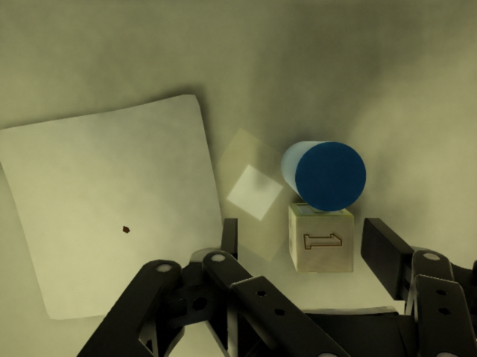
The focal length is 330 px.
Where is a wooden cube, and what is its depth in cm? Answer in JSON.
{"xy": [330, 233], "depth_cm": 16.4}
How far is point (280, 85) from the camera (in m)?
0.19
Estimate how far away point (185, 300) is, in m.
0.11
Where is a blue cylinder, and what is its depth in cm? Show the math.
Pixel: (324, 162)
Edge pixels: (323, 141), (323, 211)
Span in pixels = 211 - 141 = 70 px
Actual span ≈ 2.9 cm
Depth = focal length * actual span / span in pixels = 330 * 2.9 / 70 = 13.7 cm
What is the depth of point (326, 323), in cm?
9.0
